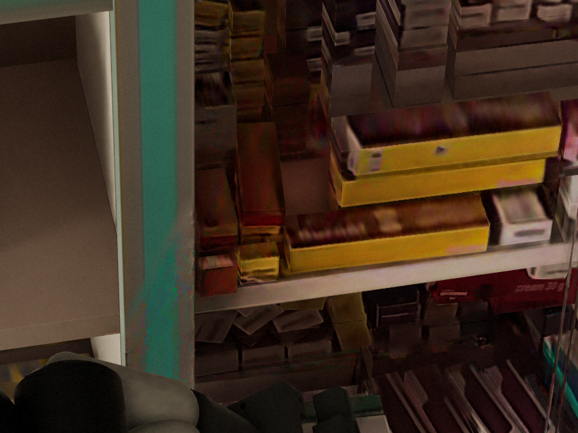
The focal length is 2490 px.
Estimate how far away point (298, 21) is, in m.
1.668
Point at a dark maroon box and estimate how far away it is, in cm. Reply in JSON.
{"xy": [473, 389], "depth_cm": 188.0}
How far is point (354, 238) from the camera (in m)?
1.630
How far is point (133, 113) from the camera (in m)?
1.447
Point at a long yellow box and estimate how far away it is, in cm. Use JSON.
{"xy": [318, 241], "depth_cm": 162.8}
